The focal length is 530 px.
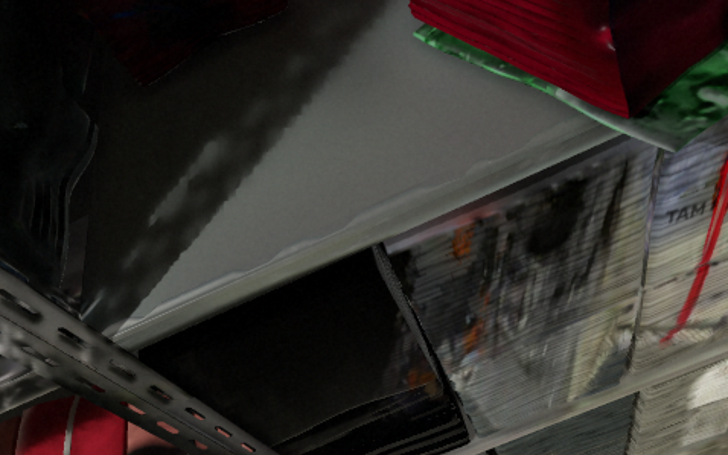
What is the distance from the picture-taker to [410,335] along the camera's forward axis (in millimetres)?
481

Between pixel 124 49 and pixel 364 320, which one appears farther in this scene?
pixel 124 49

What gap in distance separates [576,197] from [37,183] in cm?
42.2

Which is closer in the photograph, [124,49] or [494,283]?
[494,283]

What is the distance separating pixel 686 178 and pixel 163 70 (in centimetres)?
50.5

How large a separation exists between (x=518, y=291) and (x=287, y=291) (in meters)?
0.21

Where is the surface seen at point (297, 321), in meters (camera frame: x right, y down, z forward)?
(-0.054, 0.077, 0.424)

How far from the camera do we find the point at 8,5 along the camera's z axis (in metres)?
0.46

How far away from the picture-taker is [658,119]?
12.79 inches

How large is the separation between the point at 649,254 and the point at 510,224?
7.17 inches

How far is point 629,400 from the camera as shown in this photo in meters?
0.79

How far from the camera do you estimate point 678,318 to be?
61.6 cm

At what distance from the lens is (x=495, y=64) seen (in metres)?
0.40

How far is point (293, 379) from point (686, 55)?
38.5 centimetres

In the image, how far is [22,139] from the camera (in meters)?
0.43

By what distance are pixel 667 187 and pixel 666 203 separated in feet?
0.07

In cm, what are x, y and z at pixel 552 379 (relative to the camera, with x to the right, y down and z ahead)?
(22.7, 18.5, 64.7)

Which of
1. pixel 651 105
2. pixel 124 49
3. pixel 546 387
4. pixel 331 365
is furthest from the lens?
pixel 546 387

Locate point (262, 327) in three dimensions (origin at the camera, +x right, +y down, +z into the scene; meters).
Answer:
(-0.081, 0.081, 0.418)

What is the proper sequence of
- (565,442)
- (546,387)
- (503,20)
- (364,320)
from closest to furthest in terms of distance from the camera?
1. (503,20)
2. (364,320)
3. (546,387)
4. (565,442)

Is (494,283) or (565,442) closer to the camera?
(494,283)

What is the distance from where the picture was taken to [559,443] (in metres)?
0.86

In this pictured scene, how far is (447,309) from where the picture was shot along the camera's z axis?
1.531 feet
